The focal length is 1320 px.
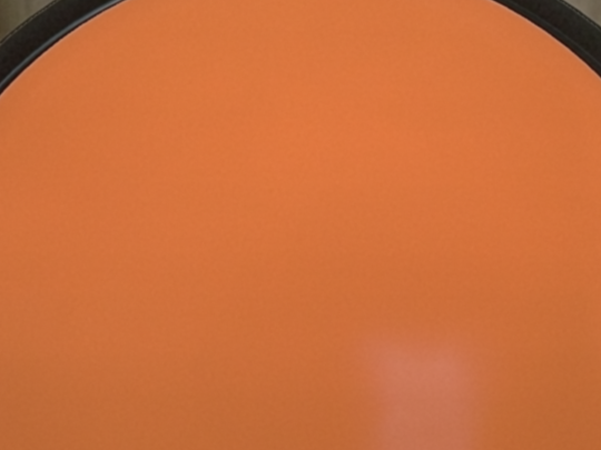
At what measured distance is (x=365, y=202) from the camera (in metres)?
0.115

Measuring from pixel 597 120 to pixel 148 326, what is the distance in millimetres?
44

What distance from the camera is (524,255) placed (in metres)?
0.114

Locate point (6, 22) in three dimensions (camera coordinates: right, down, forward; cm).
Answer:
(-5.6, -3.9, 25.3)

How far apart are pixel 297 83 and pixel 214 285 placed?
2.0 cm

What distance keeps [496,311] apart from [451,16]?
1.11 inches

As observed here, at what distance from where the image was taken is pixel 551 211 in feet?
0.379

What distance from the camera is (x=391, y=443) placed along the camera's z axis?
0.360ft

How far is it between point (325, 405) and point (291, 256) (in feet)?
0.043

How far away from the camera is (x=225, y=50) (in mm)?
120

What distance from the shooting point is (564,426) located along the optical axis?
110 millimetres

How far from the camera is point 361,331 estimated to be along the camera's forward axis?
0.368 ft

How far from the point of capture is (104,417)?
11.1 centimetres

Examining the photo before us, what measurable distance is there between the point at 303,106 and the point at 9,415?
0.121 ft

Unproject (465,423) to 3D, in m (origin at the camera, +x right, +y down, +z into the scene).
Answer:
(0.014, 0.017, 0.110)

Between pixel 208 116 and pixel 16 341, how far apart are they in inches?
1.02

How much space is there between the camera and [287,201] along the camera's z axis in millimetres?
115

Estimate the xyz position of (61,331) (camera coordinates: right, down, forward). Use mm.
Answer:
(-20, 9, 113)
